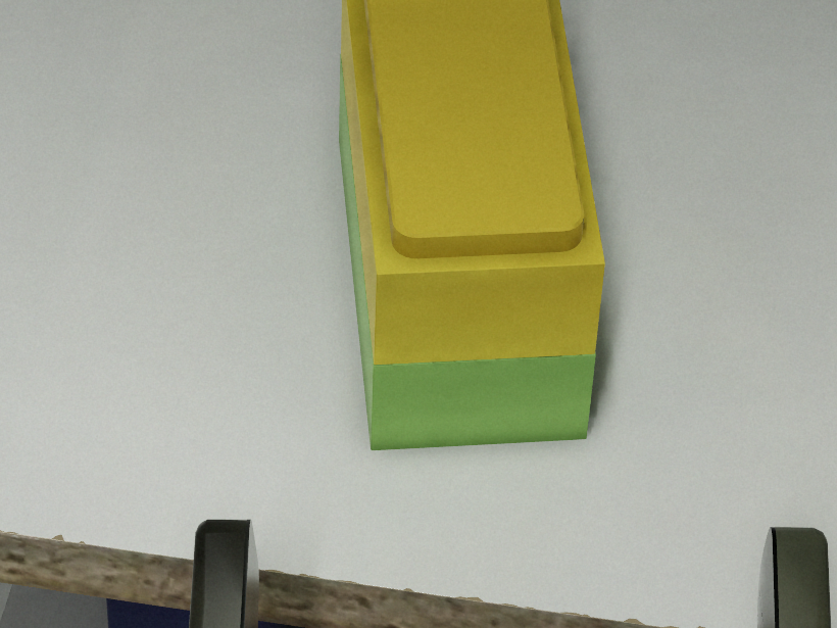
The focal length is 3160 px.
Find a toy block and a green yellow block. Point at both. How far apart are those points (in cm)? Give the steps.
Toy block: pixel (493, 218), depth ~ 43.5 cm
Green yellow block: pixel (464, 415), depth ~ 45.9 cm
Offset across the image ~ 2.7 cm
Depth offset = 45.9 - 43.5 = 2.4 cm
Straight-line distance = sqrt(offset across the image**2 + depth offset**2) = sqrt(2.7**2 + 2.4**2) = 3.6 cm
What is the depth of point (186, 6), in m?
0.525
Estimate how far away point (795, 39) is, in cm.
52.1
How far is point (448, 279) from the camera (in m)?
0.436
